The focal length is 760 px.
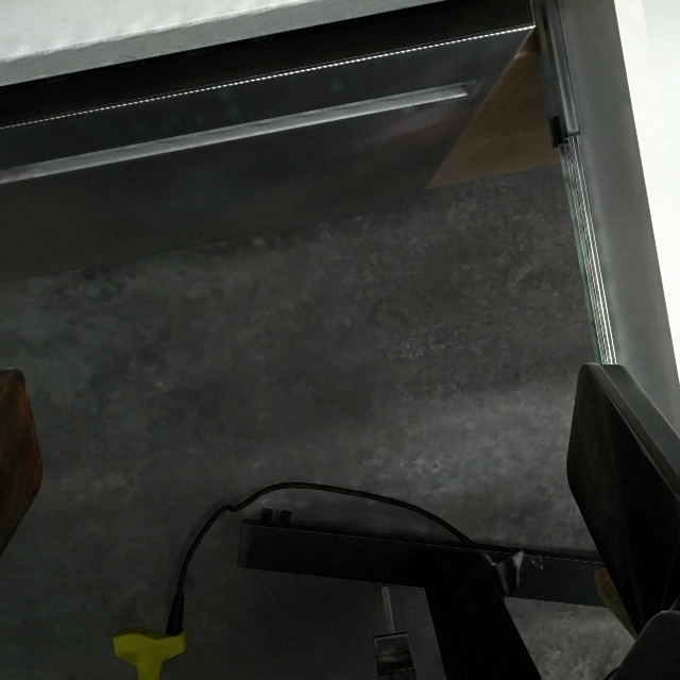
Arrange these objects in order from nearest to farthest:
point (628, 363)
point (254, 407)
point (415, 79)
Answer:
point (415, 79) < point (628, 363) < point (254, 407)

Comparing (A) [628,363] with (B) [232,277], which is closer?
(A) [628,363]

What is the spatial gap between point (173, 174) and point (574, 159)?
27.6cm

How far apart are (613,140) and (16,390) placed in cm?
36.4

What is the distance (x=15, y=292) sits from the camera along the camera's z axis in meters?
1.184

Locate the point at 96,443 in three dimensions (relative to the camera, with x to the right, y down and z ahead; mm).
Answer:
(-382, 162, 1194)

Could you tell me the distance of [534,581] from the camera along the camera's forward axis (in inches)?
43.81

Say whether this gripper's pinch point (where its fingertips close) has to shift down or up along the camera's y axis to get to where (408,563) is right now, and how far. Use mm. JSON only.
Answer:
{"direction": "down", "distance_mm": 320}

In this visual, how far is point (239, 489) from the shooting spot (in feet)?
3.916

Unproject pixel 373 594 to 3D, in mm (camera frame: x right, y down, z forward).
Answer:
(53, 400, 1198)

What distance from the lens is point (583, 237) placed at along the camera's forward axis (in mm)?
476

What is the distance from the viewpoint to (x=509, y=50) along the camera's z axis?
39.2cm

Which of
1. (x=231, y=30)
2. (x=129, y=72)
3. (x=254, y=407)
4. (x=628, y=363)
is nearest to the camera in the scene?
(x=231, y=30)

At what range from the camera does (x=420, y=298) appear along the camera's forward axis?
46.16 inches

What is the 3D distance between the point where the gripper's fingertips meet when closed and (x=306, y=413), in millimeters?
1060

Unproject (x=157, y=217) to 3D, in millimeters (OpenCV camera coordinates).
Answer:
(-175, -118, 732)

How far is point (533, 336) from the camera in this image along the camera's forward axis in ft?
3.845

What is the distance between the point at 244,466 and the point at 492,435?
38.9 centimetres

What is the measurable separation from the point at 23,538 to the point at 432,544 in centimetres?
64.2

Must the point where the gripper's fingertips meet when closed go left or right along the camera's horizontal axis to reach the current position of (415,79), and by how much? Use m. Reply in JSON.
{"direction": "right", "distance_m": 0.047}

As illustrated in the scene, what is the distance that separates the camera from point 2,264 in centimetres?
86.4

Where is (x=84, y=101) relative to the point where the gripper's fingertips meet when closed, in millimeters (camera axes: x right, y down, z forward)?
(-118, -123, 236)

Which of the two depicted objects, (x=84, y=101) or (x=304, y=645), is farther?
(x=304, y=645)

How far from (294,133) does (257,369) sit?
0.724 metres

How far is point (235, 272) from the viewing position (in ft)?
3.858

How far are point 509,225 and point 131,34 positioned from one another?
92.6 cm

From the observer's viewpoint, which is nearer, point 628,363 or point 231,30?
point 231,30
